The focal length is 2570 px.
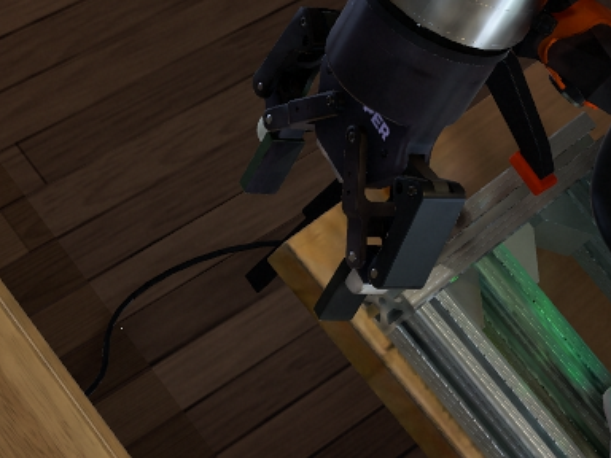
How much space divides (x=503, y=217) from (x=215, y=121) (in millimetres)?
1206

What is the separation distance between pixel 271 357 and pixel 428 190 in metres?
1.65

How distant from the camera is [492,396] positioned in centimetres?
169.7

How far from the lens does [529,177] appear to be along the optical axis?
181.2cm

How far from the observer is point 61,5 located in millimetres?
2927

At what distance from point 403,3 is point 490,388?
58.0 centimetres

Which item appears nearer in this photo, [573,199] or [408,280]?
[408,280]

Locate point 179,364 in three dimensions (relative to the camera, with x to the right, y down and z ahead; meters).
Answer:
(-0.136, 0.146, 2.758)

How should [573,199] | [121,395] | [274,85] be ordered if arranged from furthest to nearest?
[121,395] → [573,199] → [274,85]

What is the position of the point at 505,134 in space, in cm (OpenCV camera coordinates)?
(14.7, -7.0, 189.3)

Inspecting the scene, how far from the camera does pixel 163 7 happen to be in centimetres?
301.3

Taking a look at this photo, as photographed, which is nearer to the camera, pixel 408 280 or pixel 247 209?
pixel 408 280

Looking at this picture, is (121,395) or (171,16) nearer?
(121,395)

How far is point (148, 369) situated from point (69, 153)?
10.49 inches

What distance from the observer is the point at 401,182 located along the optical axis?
120.1 centimetres

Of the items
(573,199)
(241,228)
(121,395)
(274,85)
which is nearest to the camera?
(274,85)

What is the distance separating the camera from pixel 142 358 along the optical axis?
8.974 ft

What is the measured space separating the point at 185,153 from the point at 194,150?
15mm

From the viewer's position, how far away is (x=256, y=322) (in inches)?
112.12

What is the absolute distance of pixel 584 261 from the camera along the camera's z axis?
1858 mm

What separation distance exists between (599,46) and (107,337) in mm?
1552

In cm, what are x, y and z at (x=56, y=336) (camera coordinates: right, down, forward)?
(-26.1, 11.2, 268.8)

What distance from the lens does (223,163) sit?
2.94 metres
